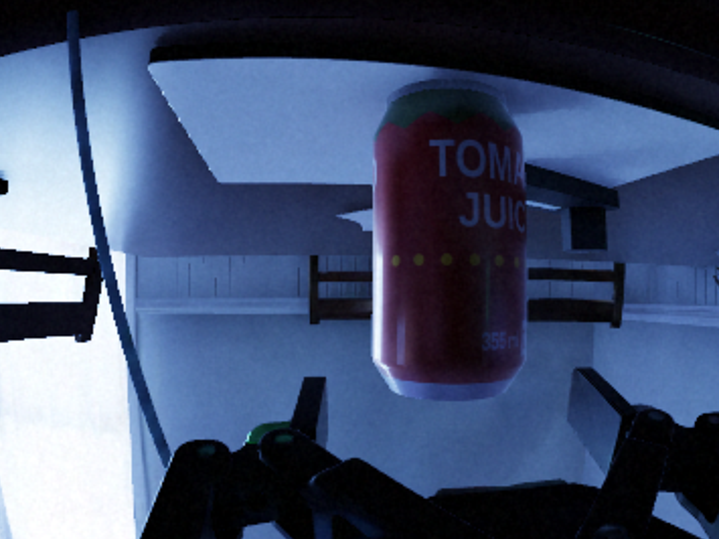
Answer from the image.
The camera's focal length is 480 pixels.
(1) To aim at the flat white board at x=258, y=102, where should the TCP go, across and up or down?
Solution: Left by 7.6 centimeters / up by 10.6 centimeters.
(2) gripper pushed 40 centimeters where it points... still short of the black rectangular block at x=551, y=189? Write 1 for yes and 0 for no.
Solution: 0
(3) Tell me the horizontal and vertical moves to align the end effector with the red juice can at x=460, y=270.
Solution: Right by 0.5 centimeters / up by 4.0 centimeters.
(4) How should the TCP move vertically in its camera image, up or down, to point straight at pixel x=400, y=288?
Solution: Up.
(5) fingertips to pixel x=183, y=142, full move in tool frame pls
Solution: Left by 13.8 centimeters / up by 9.6 centimeters / forward by 12.7 centimeters.
(6) Which horizontal and vertical shift centers the end effector on the black rectangular block at x=551, y=189?
Solution: Right by 9.7 centimeters / up by 6.8 centimeters.
(7) What's the remaining forward stroke to the flat white board at x=258, y=102?
Solution: 5.6 centimeters.
